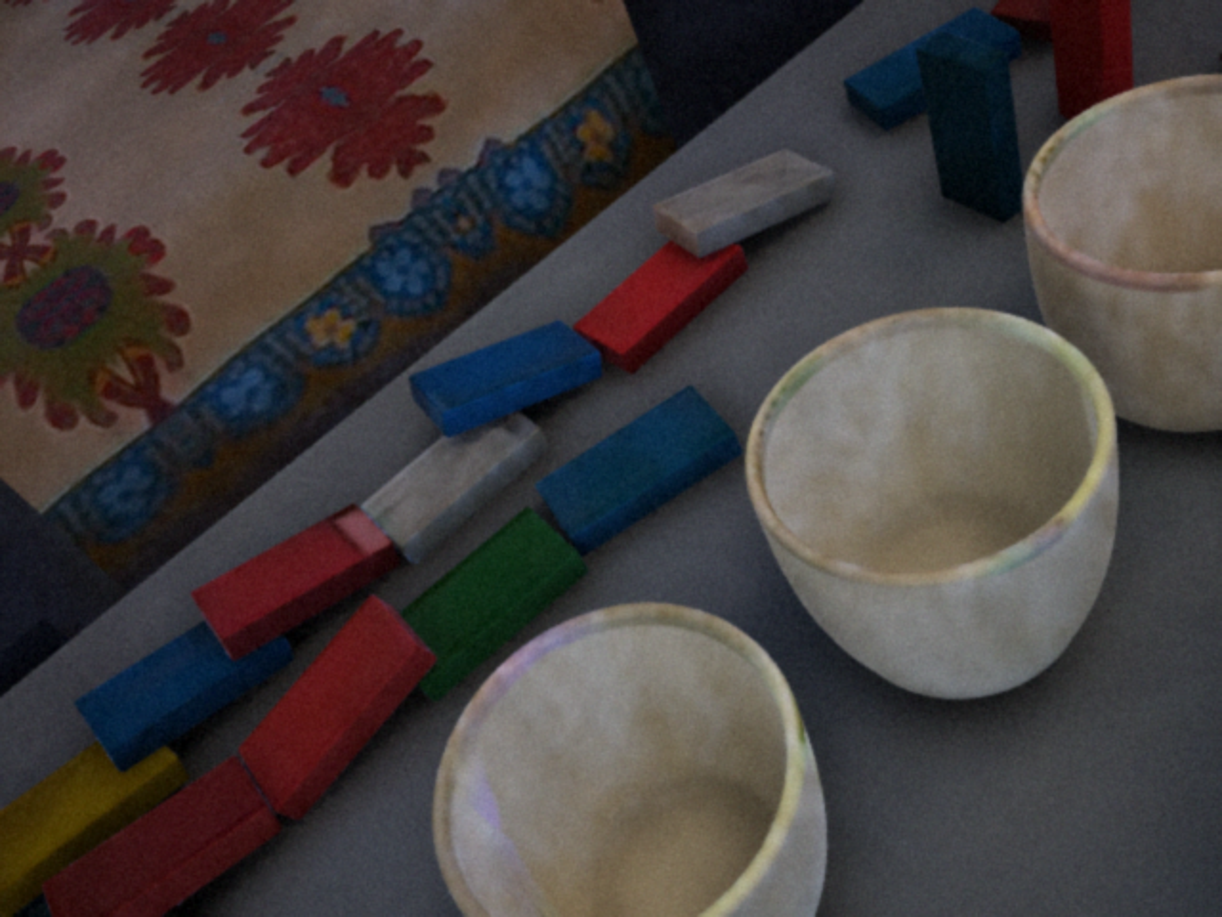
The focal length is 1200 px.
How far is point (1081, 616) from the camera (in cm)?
19.7
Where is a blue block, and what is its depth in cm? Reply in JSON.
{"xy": [604, 491], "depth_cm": 27.0}
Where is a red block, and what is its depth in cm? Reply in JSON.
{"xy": [228, 795], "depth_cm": 24.7}
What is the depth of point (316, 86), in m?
0.639
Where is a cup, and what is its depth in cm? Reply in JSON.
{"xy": [909, 541], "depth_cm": 23.5}
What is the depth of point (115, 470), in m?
0.553
